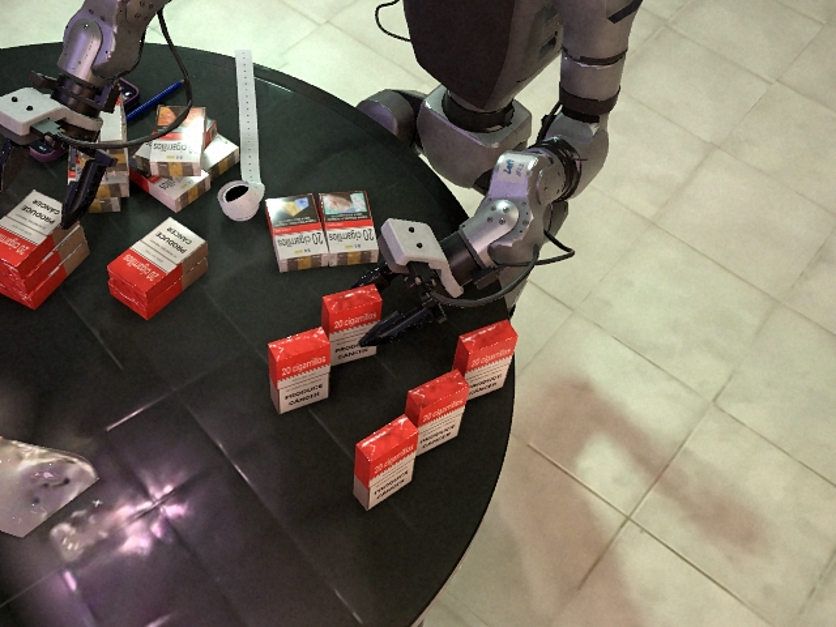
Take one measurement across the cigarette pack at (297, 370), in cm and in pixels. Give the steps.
True span: about 6.2 cm
Edge pixels: (270, 379), (330, 360)
Span in pixels = sqrt((330 - 270)^2 + (379 - 360)^2) = 63 px
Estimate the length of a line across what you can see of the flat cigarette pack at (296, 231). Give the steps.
True span: about 5.7 cm
Edge pixels: (271, 238), (321, 226)
Span in pixels = sqrt((321 - 271)^2 + (238 - 226)^2) = 51 px
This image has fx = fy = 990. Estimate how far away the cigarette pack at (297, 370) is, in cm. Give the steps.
Distance from the camera = focal length * true span / span in pixels = 990 * 6.2 / 63 = 97.4 cm
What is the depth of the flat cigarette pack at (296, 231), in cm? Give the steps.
Distance from the camera = focal length * true span / span in pixels = 990 * 5.7 / 51 = 110.6 cm
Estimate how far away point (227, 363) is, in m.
1.023
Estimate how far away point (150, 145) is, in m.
1.136
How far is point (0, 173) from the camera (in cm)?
101.6
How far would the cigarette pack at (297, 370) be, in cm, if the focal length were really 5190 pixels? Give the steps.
Distance from the camera = focal length * true span / span in pixels = 5190 * 6.2 / 63 = 510.8 cm
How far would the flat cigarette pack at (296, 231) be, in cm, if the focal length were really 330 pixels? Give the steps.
Distance from the camera = focal length * true span / span in pixels = 330 * 5.7 / 51 = 36.9 cm
